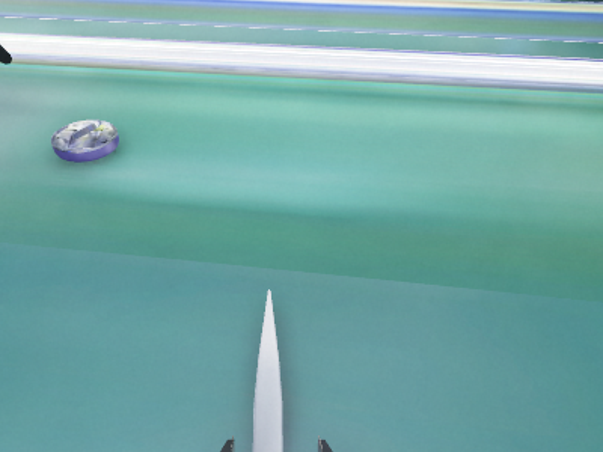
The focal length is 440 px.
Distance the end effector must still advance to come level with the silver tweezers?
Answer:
around 25 millimeters
